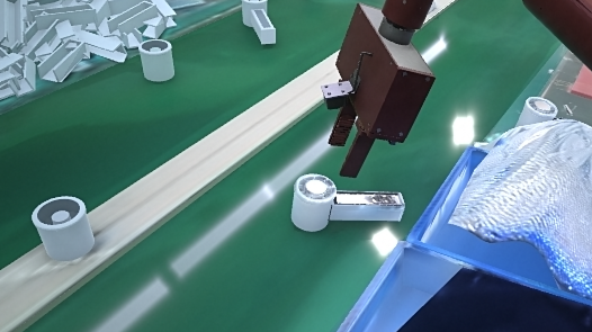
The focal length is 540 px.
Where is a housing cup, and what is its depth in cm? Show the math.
Pixel: (158, 62)
Endpoints: (154, 39), (158, 80)
Apparent span = sqrt((158 - 154)**2 + (80 - 39)**2) = 41 px
True span ~ 7.6 cm
Depth = focal length * true span / apparent span = 540 * 7.6 / 41 = 100.1 cm
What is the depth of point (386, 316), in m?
0.624
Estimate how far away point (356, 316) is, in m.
0.548
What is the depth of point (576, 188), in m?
0.704
